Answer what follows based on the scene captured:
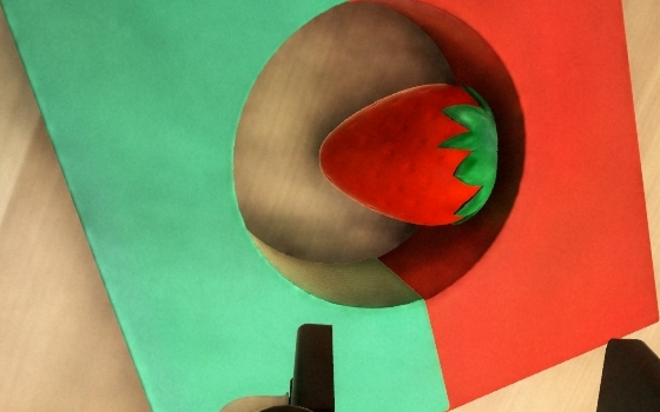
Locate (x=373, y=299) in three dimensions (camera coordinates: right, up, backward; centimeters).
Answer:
(1.1, -2.5, -21.1)

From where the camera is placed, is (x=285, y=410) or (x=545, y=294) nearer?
(x=285, y=410)

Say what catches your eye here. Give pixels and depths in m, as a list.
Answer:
- small toy fruit [394, 159]: 0.202 m

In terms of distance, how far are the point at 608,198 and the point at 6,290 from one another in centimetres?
16.6

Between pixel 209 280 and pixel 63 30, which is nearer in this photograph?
pixel 63 30

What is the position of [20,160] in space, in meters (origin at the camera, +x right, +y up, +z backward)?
(-0.080, 0.012, -0.205)

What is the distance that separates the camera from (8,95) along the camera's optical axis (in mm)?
200

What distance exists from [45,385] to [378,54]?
5.22 inches

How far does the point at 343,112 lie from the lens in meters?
0.229

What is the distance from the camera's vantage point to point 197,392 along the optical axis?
0.640 ft

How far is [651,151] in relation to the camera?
0.267 m

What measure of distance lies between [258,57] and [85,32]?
0.124 ft

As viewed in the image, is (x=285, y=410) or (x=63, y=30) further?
(x=63, y=30)

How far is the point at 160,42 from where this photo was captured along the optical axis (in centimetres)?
17.3

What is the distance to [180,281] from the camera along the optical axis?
187 millimetres

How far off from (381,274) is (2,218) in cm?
10.4

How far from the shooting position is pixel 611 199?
0.221 meters

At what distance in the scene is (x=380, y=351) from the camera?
0.209 metres
